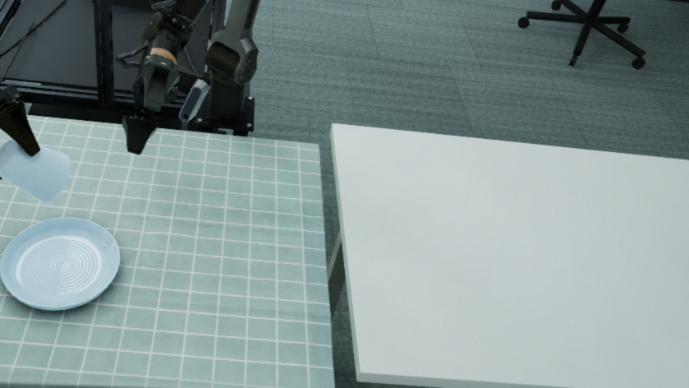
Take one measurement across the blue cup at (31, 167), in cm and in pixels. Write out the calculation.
Real size ≈ 6.6 cm
Edges: (21, 189), (42, 146)
Size in the image = √((42 - 21)² + (189 - 146)²) = 48 px
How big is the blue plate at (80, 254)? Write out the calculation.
Real size ≈ 18.4 cm
Edges: (0, 263), (119, 263)
Size in the image = 119 - 0 = 119 px
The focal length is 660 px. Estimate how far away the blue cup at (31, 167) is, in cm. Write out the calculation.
Depth = focal length · real size / size in the image = 660 · 6.6 / 48 = 90.8 cm
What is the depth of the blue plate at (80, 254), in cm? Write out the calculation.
Depth = focal length · real size / size in the image = 660 · 18.4 / 119 = 102.1 cm
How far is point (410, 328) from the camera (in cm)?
107.0
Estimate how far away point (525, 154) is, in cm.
145.4
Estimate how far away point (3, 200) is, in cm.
116.2
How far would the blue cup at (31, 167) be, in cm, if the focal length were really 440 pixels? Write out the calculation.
Depth = focal length · real size / size in the image = 440 · 6.6 / 48 = 60.5 cm
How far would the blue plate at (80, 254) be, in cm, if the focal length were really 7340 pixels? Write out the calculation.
Depth = focal length · real size / size in the image = 7340 · 18.4 / 119 = 1134.9 cm
